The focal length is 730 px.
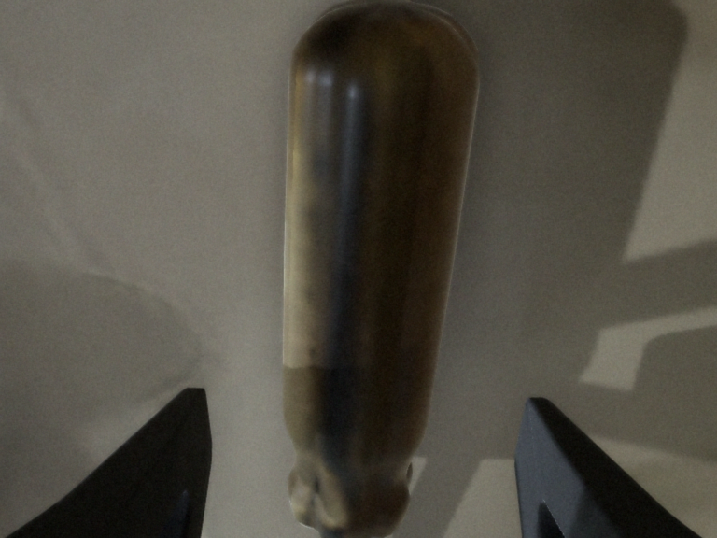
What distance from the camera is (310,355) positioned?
98 millimetres

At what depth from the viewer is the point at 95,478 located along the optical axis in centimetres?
7.9

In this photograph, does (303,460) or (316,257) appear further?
(303,460)

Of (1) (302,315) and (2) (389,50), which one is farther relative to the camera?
(1) (302,315)

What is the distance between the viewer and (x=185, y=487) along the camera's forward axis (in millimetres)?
96

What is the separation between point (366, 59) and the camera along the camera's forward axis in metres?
0.074

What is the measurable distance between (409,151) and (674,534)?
0.047 metres

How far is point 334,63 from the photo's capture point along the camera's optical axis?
7.6 centimetres

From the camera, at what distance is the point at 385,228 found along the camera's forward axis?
0.083 meters

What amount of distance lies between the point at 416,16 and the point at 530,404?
0.186 feet

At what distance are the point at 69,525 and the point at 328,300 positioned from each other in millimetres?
38

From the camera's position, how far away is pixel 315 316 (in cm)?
9.4

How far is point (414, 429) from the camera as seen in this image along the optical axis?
10.4 centimetres

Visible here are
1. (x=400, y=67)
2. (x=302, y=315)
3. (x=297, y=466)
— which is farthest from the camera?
(x=297, y=466)

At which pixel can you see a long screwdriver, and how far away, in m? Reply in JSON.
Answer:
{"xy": [358, 203], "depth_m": 0.081}

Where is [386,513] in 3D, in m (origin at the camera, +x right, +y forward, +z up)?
(0.004, 0.115, -0.038)

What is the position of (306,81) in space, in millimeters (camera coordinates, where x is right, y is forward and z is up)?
(-6, 78, 20)
